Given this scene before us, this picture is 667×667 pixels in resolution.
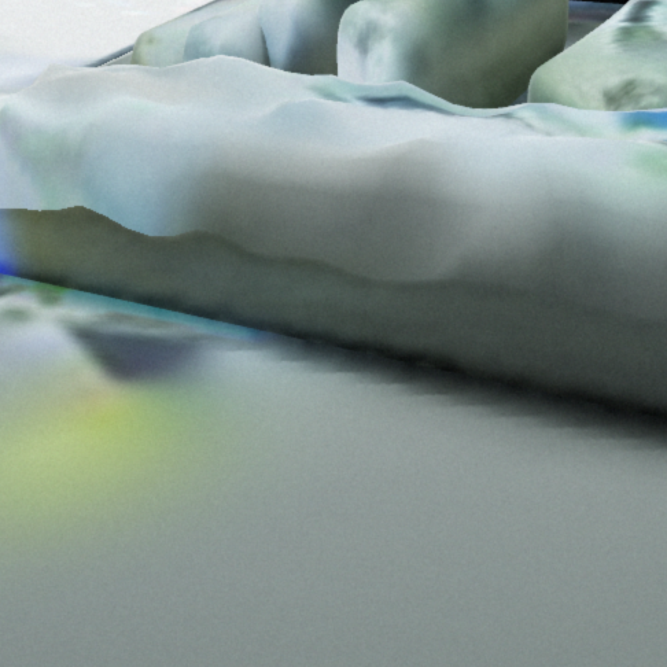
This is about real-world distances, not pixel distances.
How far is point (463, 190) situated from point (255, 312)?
12.0 centimetres

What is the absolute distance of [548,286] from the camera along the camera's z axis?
61.4 cm

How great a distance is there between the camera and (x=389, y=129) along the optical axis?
0.724m

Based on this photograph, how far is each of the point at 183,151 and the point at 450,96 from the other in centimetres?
21.1

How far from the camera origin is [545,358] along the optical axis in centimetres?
62.9

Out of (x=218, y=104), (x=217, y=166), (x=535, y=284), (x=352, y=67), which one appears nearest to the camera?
(x=535, y=284)

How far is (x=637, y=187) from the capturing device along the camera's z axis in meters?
0.623

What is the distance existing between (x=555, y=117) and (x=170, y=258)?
19.8cm

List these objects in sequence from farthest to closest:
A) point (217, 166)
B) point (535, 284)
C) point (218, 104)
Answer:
1. point (218, 104)
2. point (217, 166)
3. point (535, 284)

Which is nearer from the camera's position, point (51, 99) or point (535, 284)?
point (535, 284)

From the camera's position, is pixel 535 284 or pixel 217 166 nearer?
pixel 535 284

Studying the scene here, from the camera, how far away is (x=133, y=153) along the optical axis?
72.9 cm

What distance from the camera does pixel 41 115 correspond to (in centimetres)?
77.5

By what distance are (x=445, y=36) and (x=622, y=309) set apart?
0.987 feet

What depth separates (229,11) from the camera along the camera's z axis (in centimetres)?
88.1

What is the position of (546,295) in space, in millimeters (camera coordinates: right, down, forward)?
(87, -15, 615)

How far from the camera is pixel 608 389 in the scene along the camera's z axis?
619mm

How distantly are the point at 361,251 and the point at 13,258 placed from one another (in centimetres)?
20.8

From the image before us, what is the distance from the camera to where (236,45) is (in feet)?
2.791

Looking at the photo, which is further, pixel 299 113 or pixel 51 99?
pixel 51 99

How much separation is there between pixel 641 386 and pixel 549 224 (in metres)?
0.076

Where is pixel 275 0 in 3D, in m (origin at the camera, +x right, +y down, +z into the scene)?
(-0.033, -0.189, 0.863)

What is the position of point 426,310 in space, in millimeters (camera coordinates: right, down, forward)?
(40, -10, 651)
